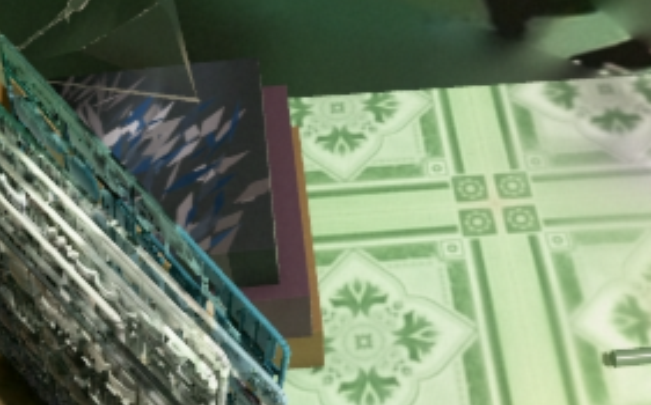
Is the camera closer to the empty clear plastic bag at (140, 35) than to the gray plastic runners at (126, 396)? -> no
Determine the distance from the gray plastic runners at (126, 396) to the empty clear plastic bag at (140, 35). -> 43.5 cm
If you measured straight from the spot at (330, 352) to the spot at (642, 21) with a ruler, what would you get? -> 49.0 cm
Is the spot at (503, 151) nearer than 200 cm to the camera or not? -> yes
